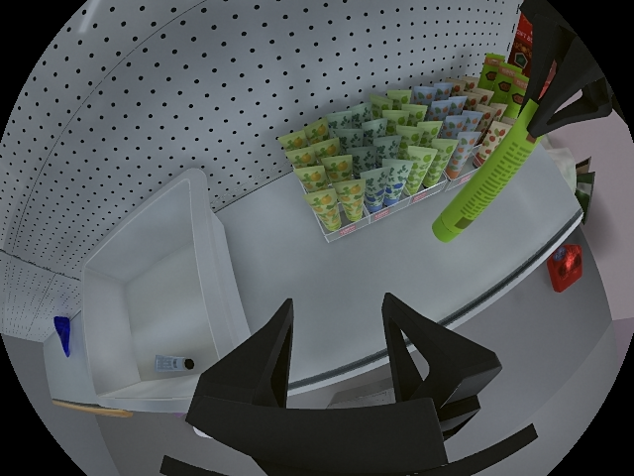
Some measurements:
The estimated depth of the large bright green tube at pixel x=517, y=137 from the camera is 99 millimeters.
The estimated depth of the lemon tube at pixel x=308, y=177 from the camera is 265 millimeters.
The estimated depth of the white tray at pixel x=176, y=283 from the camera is 379 millimeters.
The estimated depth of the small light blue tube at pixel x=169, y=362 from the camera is 308 millimeters.
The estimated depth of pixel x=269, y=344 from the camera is 76 millimeters.
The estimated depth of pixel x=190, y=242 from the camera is 400 millimeters.
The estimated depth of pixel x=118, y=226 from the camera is 314 millimeters.
